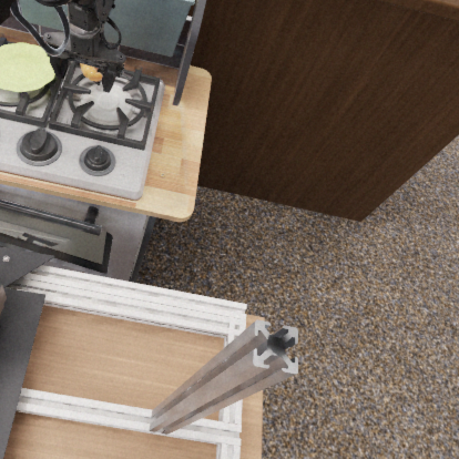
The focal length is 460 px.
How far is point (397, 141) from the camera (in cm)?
103.7
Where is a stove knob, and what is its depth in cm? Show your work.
Pixel: (32, 150)
Edge pixels: (22, 154), (54, 138)
Apparent size = √((54 - 22)² + (154 - 138)²) = 36 px
Physical size ≈ 4.6 cm
Distance = focal length × physical size / apparent size = 460 × 4.6 / 36 = 58.8 cm
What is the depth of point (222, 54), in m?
0.91
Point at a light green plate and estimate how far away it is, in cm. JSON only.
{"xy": [9, 60], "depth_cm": 66.6}
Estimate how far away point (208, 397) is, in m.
0.27
